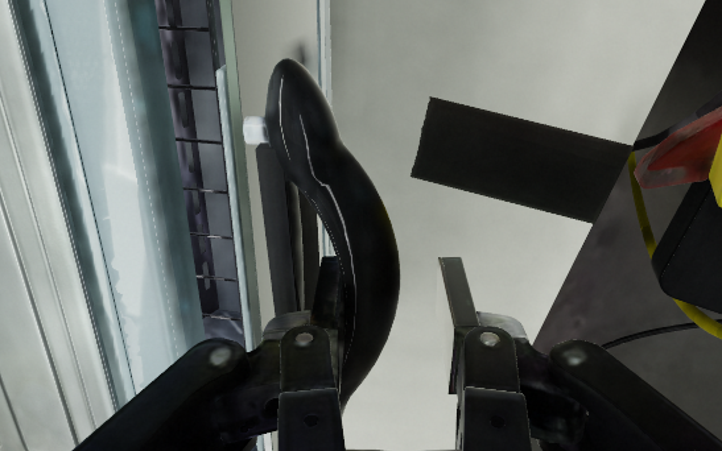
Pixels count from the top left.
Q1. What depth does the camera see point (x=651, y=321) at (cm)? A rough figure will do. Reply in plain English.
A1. Approximately 120 centimeters.

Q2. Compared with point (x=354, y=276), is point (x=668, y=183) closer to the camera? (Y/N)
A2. N

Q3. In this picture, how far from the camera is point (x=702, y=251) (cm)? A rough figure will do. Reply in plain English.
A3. It's 32 centimeters away.

